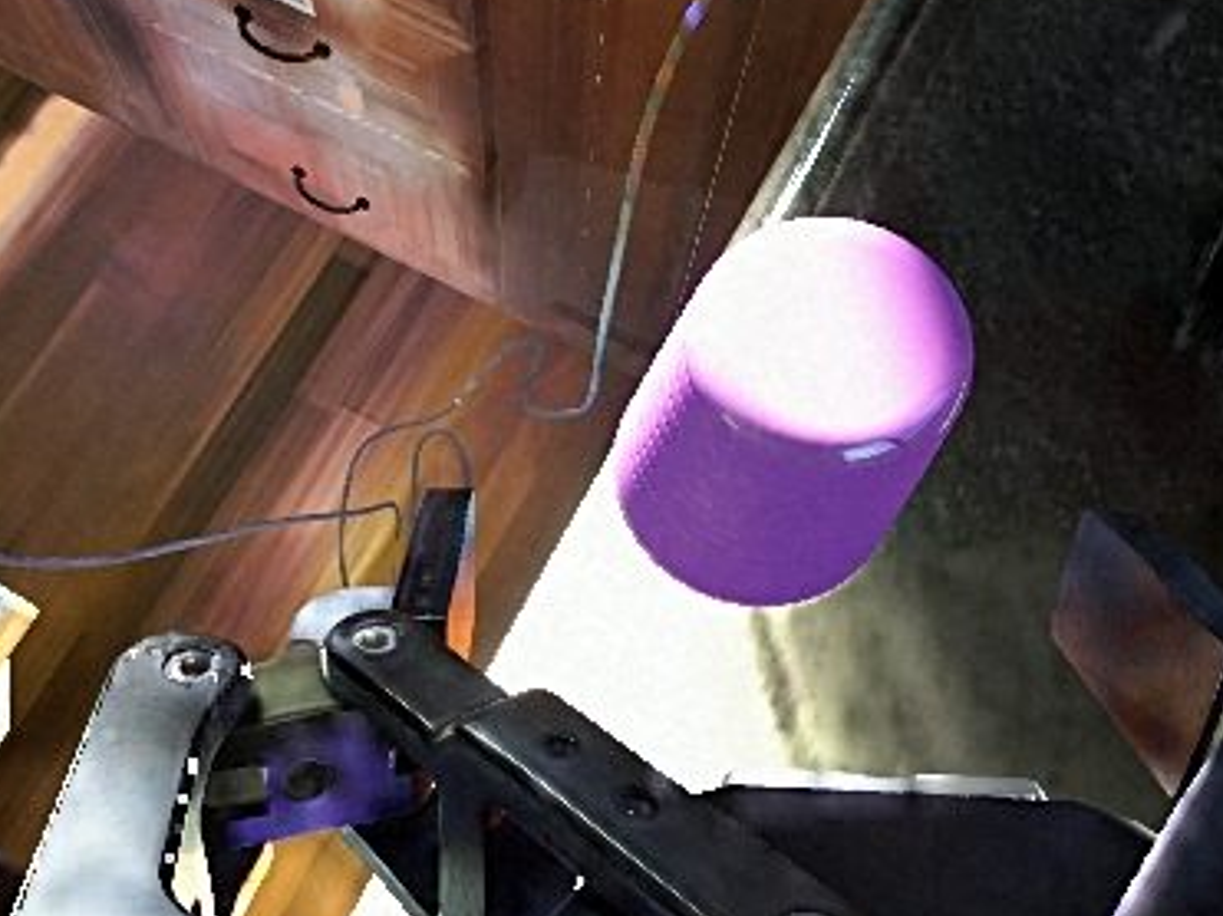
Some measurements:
### What distance separates the purple cup at pixel (730, 446) from the camera?
Approx. 21.6 cm.

### would the purple cup at pixel (730, 446) be more than 3 cm across
Yep.

